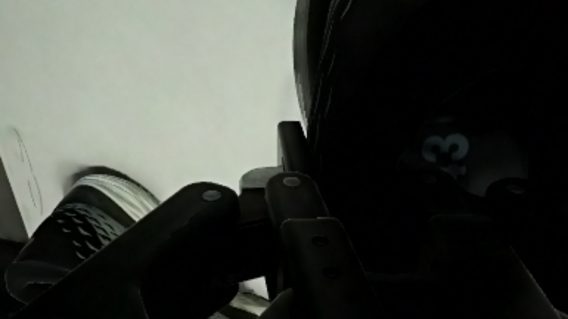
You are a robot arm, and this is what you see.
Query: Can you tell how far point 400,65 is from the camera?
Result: 4.1 inches
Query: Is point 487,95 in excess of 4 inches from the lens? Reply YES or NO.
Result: YES
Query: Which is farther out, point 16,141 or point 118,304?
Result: point 16,141
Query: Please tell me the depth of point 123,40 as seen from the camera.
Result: 14.1 inches
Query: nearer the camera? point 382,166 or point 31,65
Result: point 382,166
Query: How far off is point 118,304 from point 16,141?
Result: 16.2 inches
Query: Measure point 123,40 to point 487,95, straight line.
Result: 10.1 inches
